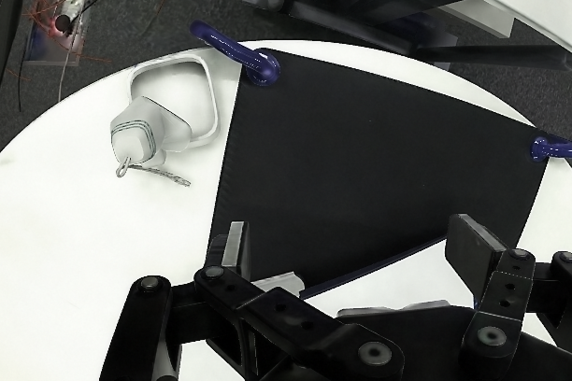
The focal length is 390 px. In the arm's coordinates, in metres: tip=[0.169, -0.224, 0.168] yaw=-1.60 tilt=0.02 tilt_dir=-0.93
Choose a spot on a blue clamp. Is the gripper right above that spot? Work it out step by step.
Blue clamp: pixel (264, 61)
Spot straight below the gripper: (304, 136)
Offset right in the picture: about -0.037 m
Offset up in the picture: about 0.073 m
Picture right, in the arm's axes = (cos(yaw), sin(yaw)) = (cos(-1.60), sin(-1.60)) = (-0.029, -1.000)
Picture up, in the arm's axes = (-sin(yaw), cos(yaw)) = (1.000, -0.029)
Move = offset right * picture right + offset up * picture up = -0.037 * (-0.029, -1.000) + 0.073 * (1.000, -0.029) = (0.074, 0.035) m
Goal = tip + move = (0.169, -0.224) + (0.074, 0.035) = (0.243, -0.189) m
Length of the move = sqrt(0.074^2 + 0.035^2) = 0.082 m
Lined up (within 0.02 m)? 0.082 >= 0.02, so no
